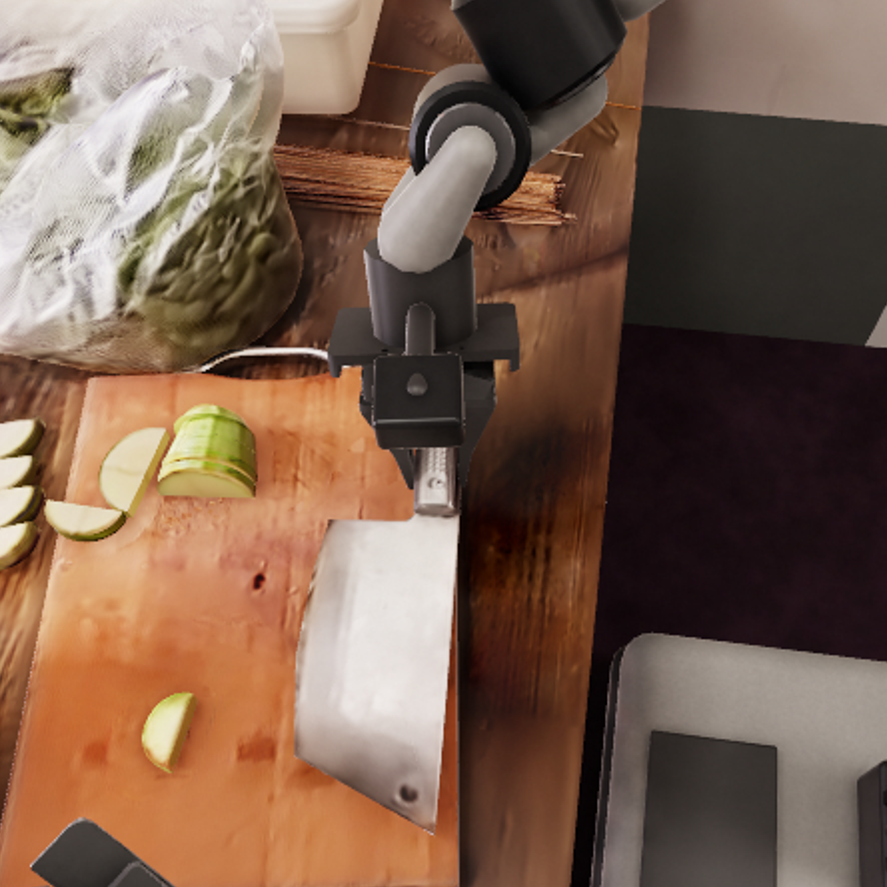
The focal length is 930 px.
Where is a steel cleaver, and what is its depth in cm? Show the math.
Location: (392, 614)
Edge pixels: (302, 629), (451, 641)
Apparent size = sqrt((451 - 302)^2 + (641 - 629)^2) = 149 px
Real size ≈ 8.5 cm
Depth = focal length * real size / apparent size = 930 * 8.5 / 149 = 53.1 cm
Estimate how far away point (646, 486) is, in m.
1.48
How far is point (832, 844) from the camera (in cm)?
105.1
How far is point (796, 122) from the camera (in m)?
1.23
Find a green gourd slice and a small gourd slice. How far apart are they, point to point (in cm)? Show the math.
Green gourd slice: pixel (116, 472), depth ≈ 60.3 cm
Small gourd slice: pixel (110, 522), depth ≈ 58.8 cm
Offset in the image plane ≈ 3.3 cm
Depth offset = 60.3 - 58.8 = 1.5 cm
Distance = sqrt(offset in the image plane^2 + depth offset^2) = sqrt(3.3^2 + 1.5^2) = 3.6 cm
